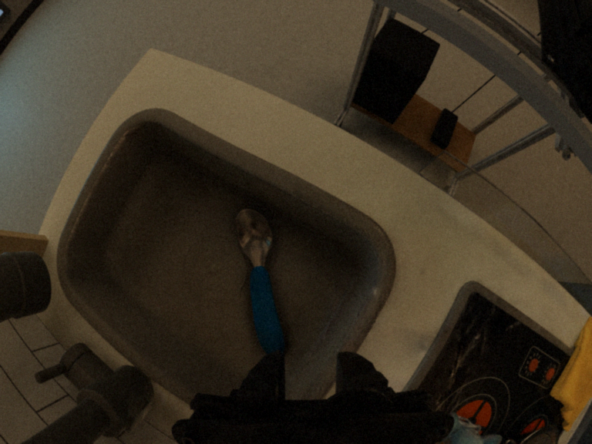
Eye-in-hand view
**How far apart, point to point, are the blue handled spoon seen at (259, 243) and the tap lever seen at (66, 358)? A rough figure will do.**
0.19 metres

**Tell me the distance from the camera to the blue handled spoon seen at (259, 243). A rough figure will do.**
0.24 metres

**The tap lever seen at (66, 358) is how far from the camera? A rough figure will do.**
0.13 metres

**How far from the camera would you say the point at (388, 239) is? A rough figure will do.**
0.17 metres

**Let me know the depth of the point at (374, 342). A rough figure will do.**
0.17 metres

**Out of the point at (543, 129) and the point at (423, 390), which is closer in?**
The point at (423, 390)

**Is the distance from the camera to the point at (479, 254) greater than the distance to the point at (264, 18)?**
Nope

